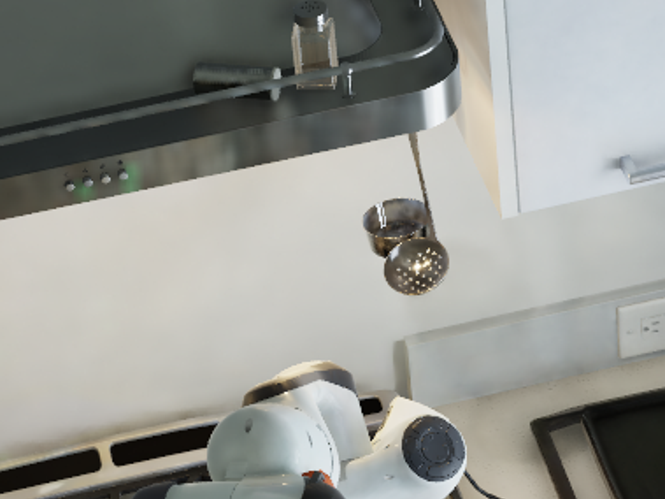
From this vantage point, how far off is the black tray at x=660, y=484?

14.8 ft

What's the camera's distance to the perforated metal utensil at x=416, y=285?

14.0 ft

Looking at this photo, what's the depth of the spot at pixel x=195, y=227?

14.7 ft

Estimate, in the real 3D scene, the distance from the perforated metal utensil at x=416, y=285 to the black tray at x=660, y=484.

1.5 ft

